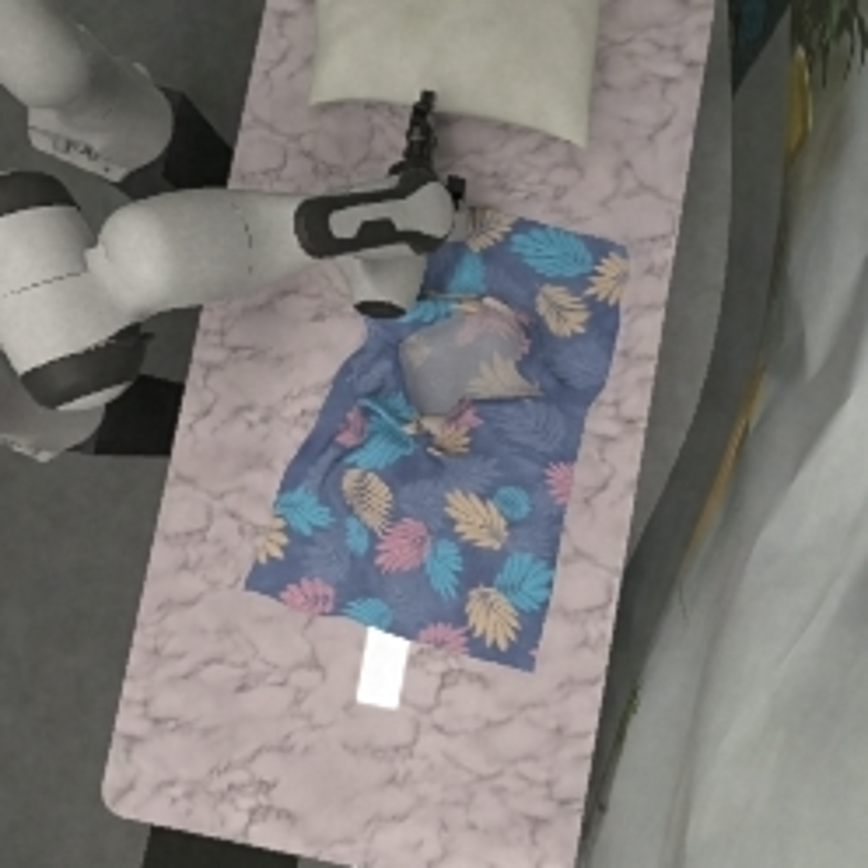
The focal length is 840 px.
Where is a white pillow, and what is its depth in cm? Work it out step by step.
Location: (425, 29)
Edges: (315, 13), (594, 59)
Apparent size = sqrt((594 - 315)^2 + (59 - 13)^2) = 283 px
Actual size: about 41.5 cm
Depth = focal length * actual size / apparent size = 840 * 41.5 / 283 = 123.2 cm
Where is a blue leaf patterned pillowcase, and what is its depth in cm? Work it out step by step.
Location: (407, 456)
Edges: (387, 632), (496, 210)
Apparent size = sqrt((496 - 387)^2 + (632 - 210)^2) = 436 px
Actual size: about 65.6 cm
Depth = focal length * actual size / apparent size = 840 * 65.6 / 436 = 126.4 cm
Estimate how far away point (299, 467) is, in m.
1.264
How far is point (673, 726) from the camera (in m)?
1.057
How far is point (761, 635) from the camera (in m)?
0.904
